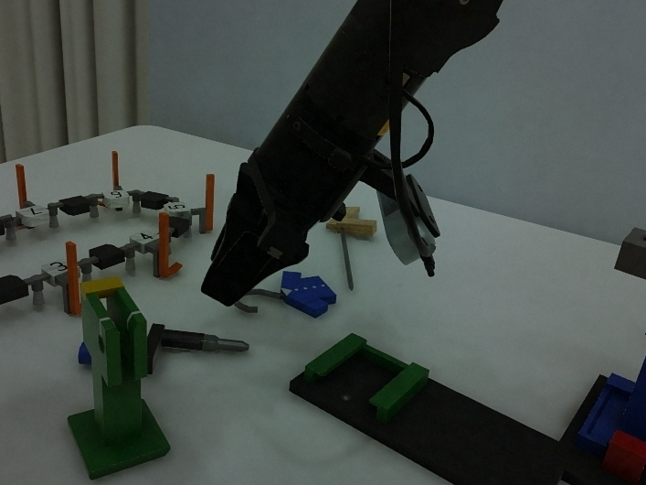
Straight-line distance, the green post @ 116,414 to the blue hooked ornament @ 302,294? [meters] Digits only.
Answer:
0.203
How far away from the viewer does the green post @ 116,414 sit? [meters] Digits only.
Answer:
0.346
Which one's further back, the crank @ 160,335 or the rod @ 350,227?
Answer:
rod
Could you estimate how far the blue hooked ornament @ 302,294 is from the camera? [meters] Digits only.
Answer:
0.518
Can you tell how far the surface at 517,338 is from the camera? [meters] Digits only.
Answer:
0.508
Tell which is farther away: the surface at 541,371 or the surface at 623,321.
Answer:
surface at 623,321
